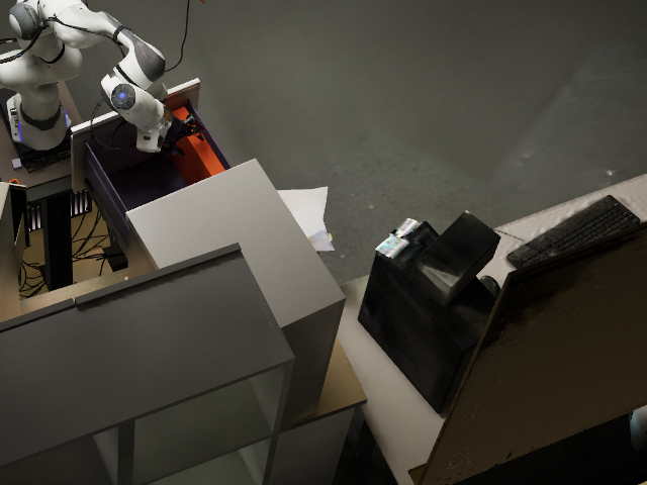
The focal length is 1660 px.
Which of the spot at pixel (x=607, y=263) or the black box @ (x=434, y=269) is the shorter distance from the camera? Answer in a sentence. Between the spot at pixel (x=607, y=263) and the black box @ (x=434, y=269), the one that comes first in depth is the spot at pixel (x=607, y=263).
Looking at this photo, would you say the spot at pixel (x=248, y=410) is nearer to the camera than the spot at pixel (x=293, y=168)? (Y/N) Y
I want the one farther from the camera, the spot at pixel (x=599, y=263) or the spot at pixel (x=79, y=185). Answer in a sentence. Of the spot at pixel (x=599, y=263) and the spot at pixel (x=79, y=185), the more distant from the viewpoint is the spot at pixel (x=79, y=185).
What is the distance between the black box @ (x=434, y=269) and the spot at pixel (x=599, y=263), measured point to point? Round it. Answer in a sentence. The real-world distance between the black box @ (x=434, y=269) and the spot at pixel (x=599, y=263) is approximately 90 cm.
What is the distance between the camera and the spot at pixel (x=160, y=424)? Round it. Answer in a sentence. The camera is separated from the spot at pixel (x=160, y=424) by 374 cm.
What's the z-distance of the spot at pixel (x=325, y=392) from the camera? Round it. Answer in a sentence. In this image, the depth of the spot at pixel (x=325, y=392) is roughly 478 cm.
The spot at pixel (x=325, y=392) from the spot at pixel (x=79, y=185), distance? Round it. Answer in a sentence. The vector from the spot at pixel (x=325, y=392) to the spot at pixel (x=79, y=185) has a length of 92 cm.
